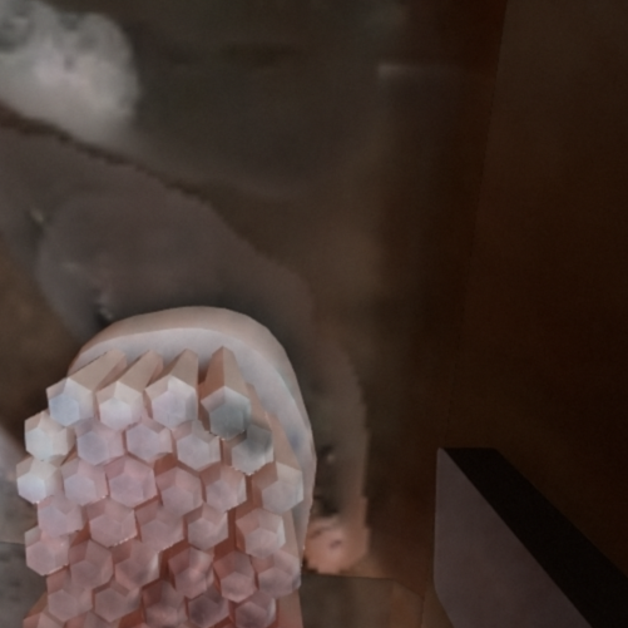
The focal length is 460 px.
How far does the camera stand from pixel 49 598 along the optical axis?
0.256 feet

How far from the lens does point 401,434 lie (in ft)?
0.399

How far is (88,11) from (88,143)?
0.026 metres

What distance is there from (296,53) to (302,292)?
0.165 feet

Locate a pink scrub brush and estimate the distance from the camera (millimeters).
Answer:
[143, 596], 81 millimeters

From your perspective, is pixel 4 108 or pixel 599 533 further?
pixel 599 533

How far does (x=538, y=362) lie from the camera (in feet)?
0.316

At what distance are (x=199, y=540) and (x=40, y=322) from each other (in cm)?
5.6

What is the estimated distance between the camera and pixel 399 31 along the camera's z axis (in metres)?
0.086

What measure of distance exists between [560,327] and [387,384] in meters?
0.038

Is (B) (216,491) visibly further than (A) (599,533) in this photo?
No

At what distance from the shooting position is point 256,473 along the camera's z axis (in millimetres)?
76

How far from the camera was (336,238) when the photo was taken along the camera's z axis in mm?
100

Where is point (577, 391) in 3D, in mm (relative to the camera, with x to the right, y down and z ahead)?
(40, 9, 92)

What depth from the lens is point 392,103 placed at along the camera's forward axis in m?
0.091

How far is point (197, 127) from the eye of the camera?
0.276 feet

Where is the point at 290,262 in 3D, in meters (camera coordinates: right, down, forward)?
(-0.007, -0.013, 0.100)
